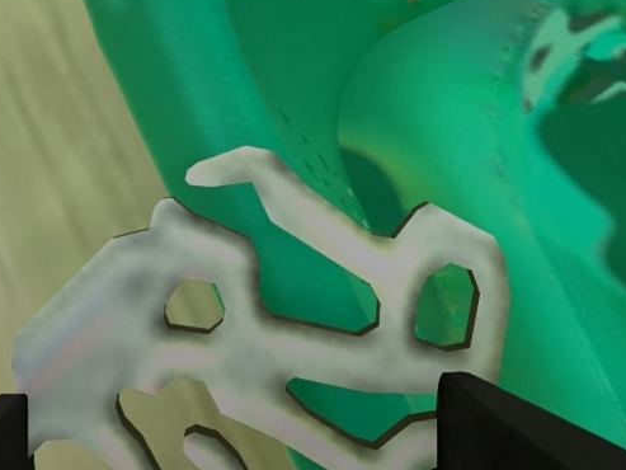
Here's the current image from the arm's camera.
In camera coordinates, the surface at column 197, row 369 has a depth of 3.6 in.
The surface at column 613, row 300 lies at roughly 8.4 in from the camera.
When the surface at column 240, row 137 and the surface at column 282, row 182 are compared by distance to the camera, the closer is the surface at column 282, row 182.
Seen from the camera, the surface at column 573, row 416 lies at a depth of 8.4 in.
